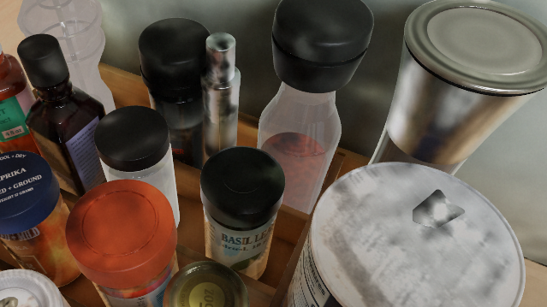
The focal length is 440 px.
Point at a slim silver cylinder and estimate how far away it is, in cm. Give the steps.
Location: (222, 73)
Endpoints: (202, 97), (238, 97)
Size in the image = 238 - 202 = 36 px
Actual size ≈ 2.3 cm
Distance from the camera = focal length · actual size / size in the image = 440 · 2.3 / 36 = 28.1 cm
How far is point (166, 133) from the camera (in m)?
0.27
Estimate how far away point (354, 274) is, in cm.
17.9
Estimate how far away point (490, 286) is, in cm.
17.5
